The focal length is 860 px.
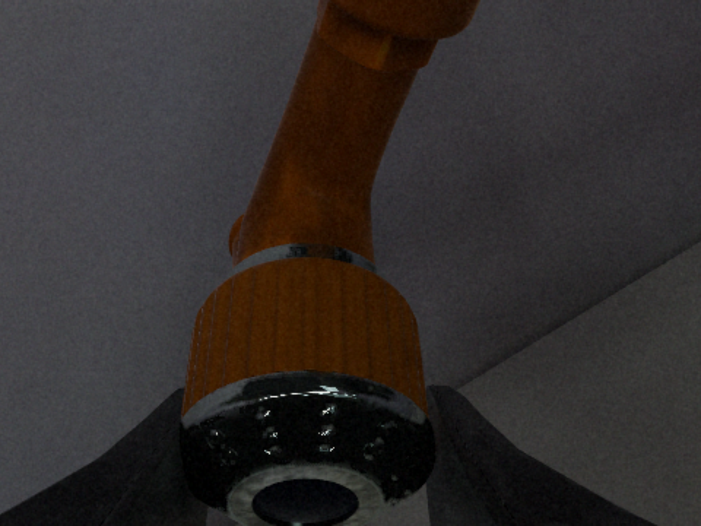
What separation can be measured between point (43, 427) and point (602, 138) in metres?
0.392

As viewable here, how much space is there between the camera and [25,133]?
44.1cm

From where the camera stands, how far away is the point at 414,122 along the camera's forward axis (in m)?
0.511

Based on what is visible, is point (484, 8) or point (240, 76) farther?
point (484, 8)

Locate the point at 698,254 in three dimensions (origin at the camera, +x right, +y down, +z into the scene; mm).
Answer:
(233, -5, 569)

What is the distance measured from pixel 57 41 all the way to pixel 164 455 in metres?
0.370

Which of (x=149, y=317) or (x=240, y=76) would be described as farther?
(x=149, y=317)

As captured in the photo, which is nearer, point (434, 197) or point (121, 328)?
point (121, 328)

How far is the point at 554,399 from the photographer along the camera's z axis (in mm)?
514

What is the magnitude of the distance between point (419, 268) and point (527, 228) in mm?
79

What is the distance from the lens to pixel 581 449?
18.61 inches

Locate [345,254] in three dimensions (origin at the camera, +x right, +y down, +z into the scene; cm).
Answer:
(-0.1, -0.1, 13.7)

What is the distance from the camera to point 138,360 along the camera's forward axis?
1.657 feet

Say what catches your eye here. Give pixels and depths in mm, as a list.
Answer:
- orange water faucet [276, 389]: 113 mm

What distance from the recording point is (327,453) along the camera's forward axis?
11.4 centimetres

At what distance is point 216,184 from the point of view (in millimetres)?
484

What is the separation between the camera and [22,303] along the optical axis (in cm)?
47.1

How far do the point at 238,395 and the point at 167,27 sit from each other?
36.9 centimetres
